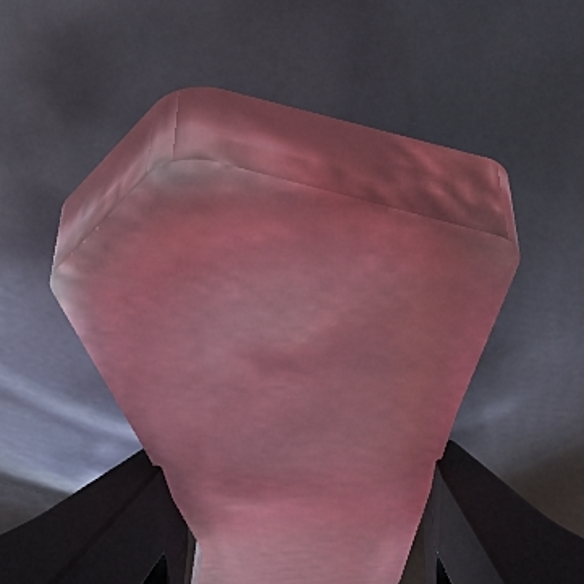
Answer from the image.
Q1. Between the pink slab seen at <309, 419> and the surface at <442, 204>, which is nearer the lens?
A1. the surface at <442, 204>

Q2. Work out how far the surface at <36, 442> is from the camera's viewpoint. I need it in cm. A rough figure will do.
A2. 20cm

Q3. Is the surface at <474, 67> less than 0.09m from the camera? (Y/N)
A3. N

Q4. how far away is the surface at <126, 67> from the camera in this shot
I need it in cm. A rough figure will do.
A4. 14cm

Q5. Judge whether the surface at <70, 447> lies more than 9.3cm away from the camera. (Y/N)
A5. Y

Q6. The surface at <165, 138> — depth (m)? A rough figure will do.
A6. 0.07m

